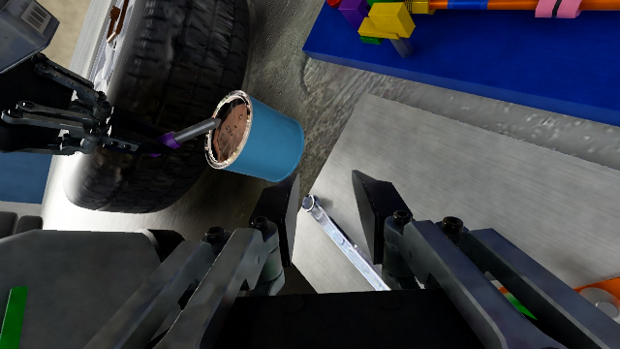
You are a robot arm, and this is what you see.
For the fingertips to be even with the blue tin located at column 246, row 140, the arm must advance 130 millimeters.
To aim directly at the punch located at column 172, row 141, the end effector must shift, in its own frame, down.
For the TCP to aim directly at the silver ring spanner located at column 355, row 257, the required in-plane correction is 29 millimeters to the right and 93 millimeters down.
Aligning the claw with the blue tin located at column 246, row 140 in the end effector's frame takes 81 millimeters to the left and 13 millimeters down.
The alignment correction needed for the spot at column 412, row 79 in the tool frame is 90 millimeters to the right and 48 millimeters up.
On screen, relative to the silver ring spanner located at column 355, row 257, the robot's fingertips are higher.
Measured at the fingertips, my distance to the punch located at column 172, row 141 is 207 millimeters.
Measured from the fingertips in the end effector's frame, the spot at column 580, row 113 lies 168 millimeters to the right, 30 millimeters up and 39 millimeters forward.
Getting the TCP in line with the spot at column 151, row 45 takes 230 millimeters to the left and 89 millimeters up.
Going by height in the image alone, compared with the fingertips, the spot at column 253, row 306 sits lower.
